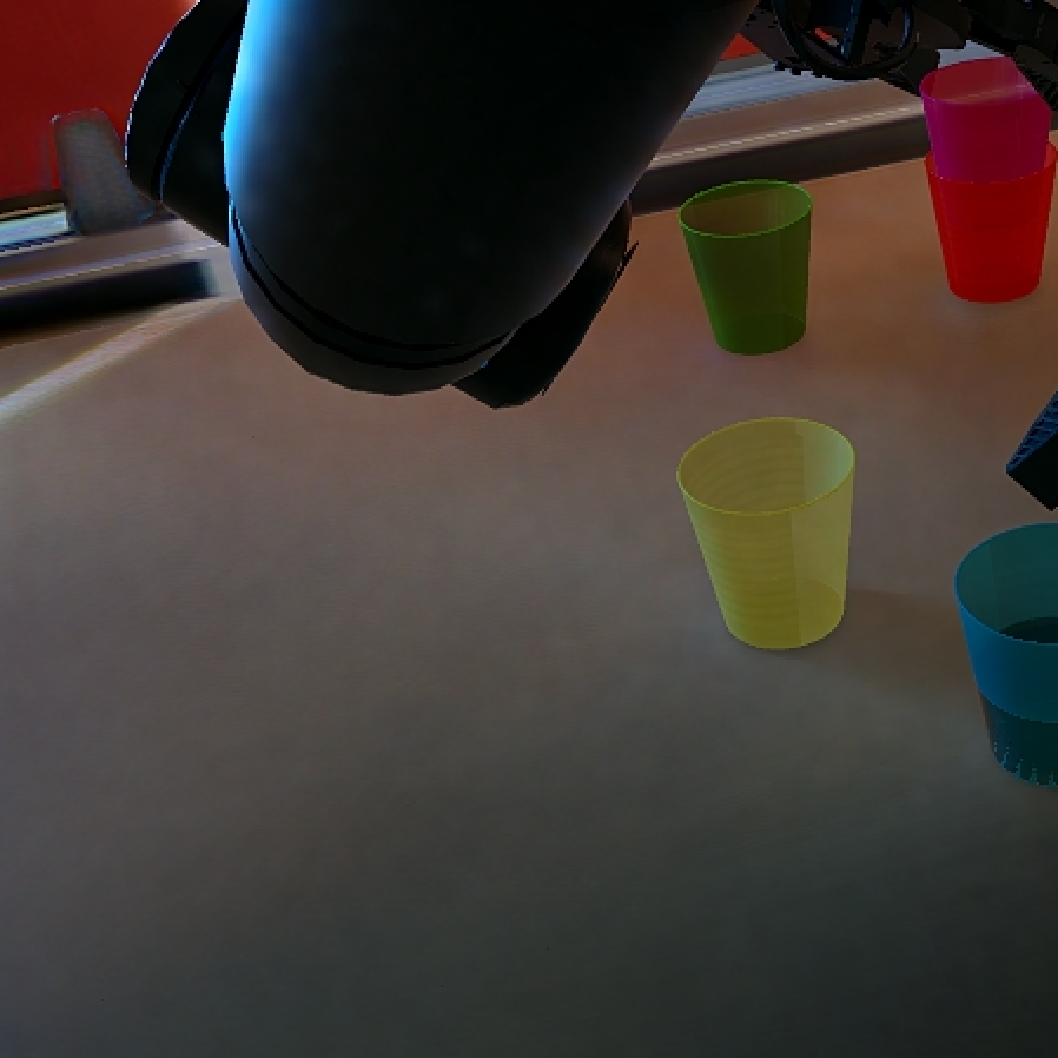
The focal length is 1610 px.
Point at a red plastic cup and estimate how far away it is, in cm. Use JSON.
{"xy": [979, 227], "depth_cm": 92.5}
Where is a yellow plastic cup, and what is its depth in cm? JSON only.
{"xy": [790, 531], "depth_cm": 66.7}
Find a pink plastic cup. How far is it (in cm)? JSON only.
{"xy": [981, 116], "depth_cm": 88.4}
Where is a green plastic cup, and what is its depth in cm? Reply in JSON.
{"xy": [755, 220], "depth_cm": 95.7}
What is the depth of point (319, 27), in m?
0.274
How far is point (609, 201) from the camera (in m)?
0.322
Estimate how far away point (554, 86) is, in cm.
26.4
